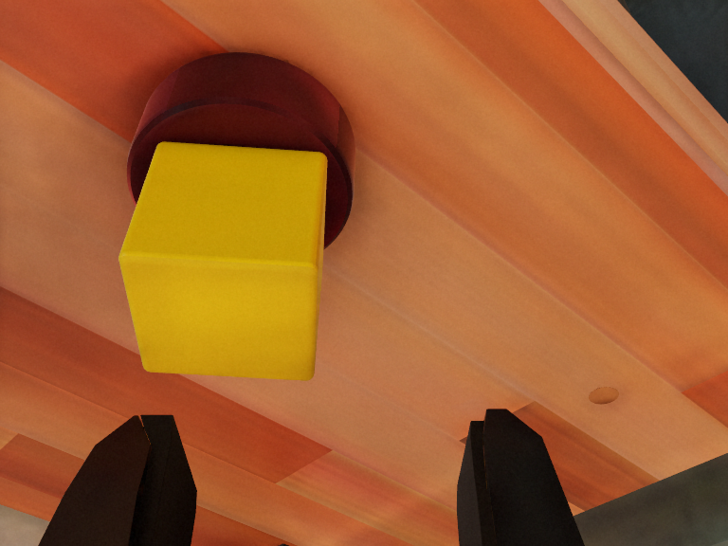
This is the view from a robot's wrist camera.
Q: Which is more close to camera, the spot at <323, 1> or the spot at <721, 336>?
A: spot at <323, 1>
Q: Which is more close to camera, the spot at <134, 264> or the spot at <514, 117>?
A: spot at <134, 264>
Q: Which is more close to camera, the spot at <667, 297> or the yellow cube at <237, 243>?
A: yellow cube at <237, 243>
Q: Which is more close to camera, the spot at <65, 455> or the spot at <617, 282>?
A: spot at <617, 282>
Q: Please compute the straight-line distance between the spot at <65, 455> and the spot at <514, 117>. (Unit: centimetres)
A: 17.8
